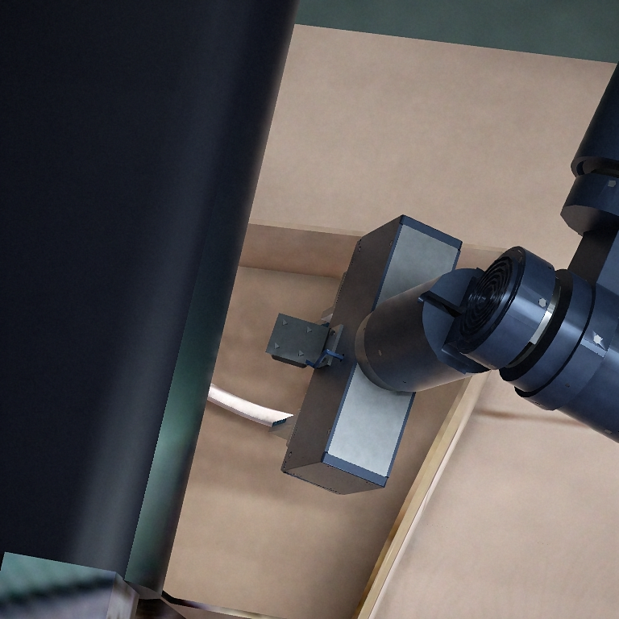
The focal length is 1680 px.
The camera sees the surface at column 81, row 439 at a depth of 88.7 cm.
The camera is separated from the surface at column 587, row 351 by 83.3 cm.
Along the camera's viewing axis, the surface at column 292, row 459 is 101.9 cm out.
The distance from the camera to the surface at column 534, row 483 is 116.3 cm.
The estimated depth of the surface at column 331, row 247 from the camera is 115.4 cm.
